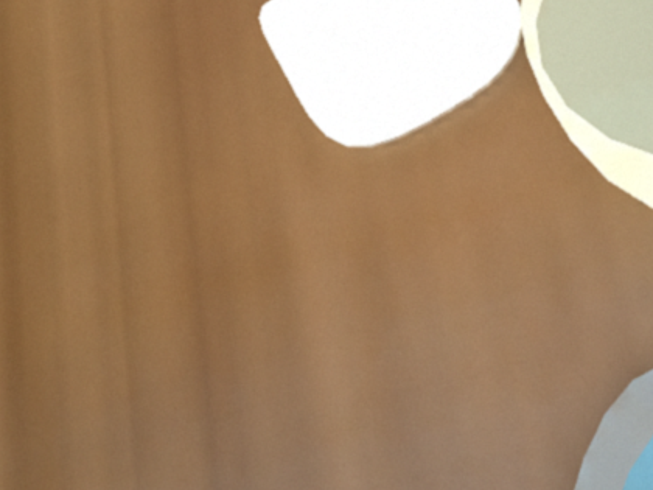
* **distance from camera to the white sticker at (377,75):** 16.1 cm
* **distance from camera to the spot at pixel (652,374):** 13.5 cm
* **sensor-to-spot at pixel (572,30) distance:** 14.9 cm
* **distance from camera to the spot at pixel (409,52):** 15.9 cm
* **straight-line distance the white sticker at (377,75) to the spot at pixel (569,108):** 2.8 cm
